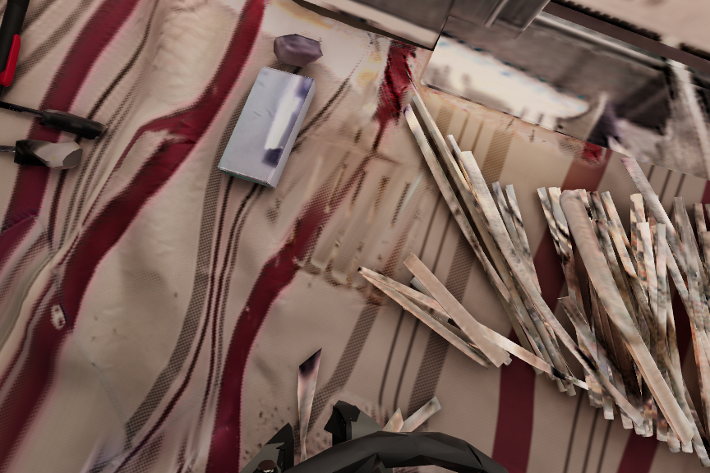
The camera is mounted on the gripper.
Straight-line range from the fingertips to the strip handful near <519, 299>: 176 mm.
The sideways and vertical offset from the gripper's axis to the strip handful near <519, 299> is 153 mm right and 82 mm up.
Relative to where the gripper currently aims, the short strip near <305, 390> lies 4 mm left and 16 mm up.
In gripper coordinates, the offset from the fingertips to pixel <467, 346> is 109 mm right, 51 mm up and 19 mm forward.
